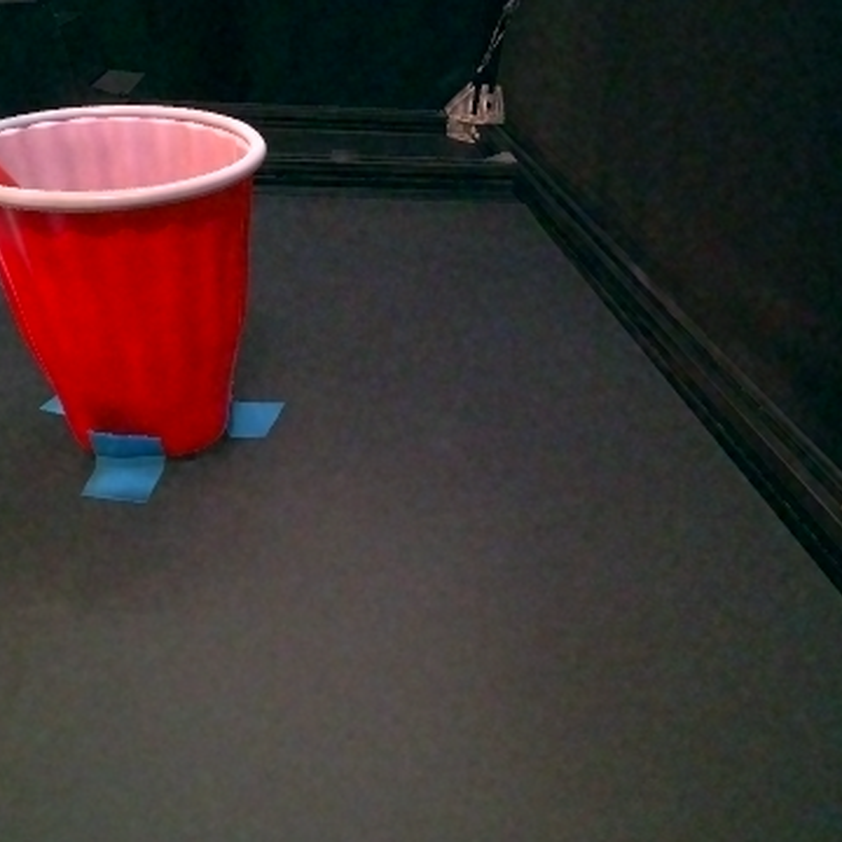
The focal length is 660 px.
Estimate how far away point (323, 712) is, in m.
0.182
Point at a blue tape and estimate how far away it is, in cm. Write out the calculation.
Pixel: (141, 468)
Opposite edges: (96, 464), (163, 472)
Apparent size = sqrt((163 - 96)^2 + (472 - 464)^2) = 67 px
True size: about 2.6 cm
Distance = focal length * true size / apparent size = 660 * 2.6 / 67 = 25.6 cm
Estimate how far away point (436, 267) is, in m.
0.416
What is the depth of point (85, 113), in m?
0.246
